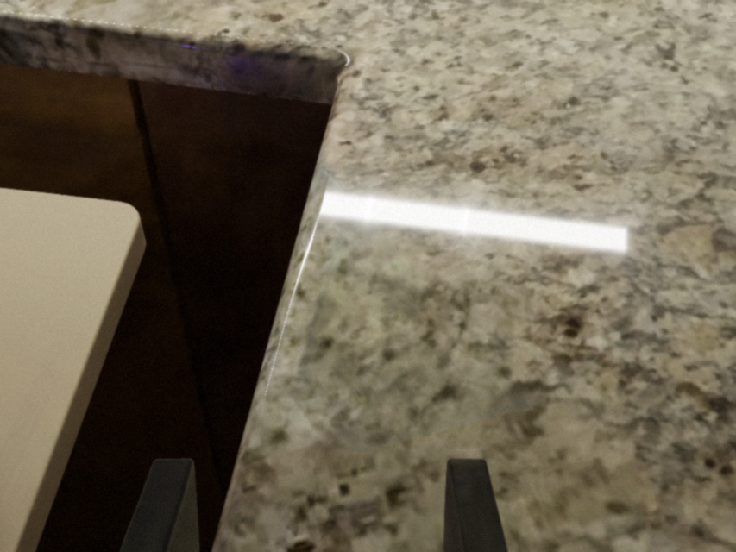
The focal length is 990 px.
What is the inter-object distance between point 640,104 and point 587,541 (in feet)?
0.739

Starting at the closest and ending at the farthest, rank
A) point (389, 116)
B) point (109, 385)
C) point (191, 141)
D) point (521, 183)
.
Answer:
1. point (521, 183)
2. point (389, 116)
3. point (191, 141)
4. point (109, 385)

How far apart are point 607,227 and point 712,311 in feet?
0.183

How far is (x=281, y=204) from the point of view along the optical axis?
62.0cm

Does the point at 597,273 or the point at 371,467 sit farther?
the point at 597,273

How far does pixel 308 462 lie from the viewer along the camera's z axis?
0.344m

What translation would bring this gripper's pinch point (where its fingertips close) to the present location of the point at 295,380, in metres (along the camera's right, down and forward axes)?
(-0.018, -0.003, 0.180)

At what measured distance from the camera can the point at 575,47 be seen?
1.622 feet

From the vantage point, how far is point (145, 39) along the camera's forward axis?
1.649 feet

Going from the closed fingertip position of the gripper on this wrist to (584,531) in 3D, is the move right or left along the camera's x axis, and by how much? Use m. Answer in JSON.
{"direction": "right", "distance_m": 0.080}

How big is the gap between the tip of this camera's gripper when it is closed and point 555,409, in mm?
190

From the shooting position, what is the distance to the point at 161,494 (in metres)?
0.166

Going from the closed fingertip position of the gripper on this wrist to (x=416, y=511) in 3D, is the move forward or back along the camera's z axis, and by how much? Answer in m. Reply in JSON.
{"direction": "forward", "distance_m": 0.147}

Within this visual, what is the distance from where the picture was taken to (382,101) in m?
0.467

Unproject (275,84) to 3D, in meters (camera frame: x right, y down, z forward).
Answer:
(-0.047, -0.098, 0.507)

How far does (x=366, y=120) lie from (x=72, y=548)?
2.715 ft

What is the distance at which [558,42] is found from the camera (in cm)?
49.7

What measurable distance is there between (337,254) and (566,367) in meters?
0.102

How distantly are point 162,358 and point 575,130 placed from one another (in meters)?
0.432

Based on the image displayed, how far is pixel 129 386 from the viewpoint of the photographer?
81.9 cm

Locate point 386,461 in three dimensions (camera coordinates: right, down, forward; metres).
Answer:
(0.007, 0.064, 0.345)

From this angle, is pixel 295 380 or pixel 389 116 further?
pixel 389 116

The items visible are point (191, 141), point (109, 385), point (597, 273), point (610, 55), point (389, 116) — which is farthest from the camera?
point (109, 385)

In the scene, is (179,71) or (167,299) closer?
(179,71)

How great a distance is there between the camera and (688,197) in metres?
0.428

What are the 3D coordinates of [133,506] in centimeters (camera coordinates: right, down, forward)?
(-23.8, 23.4, 99.9)
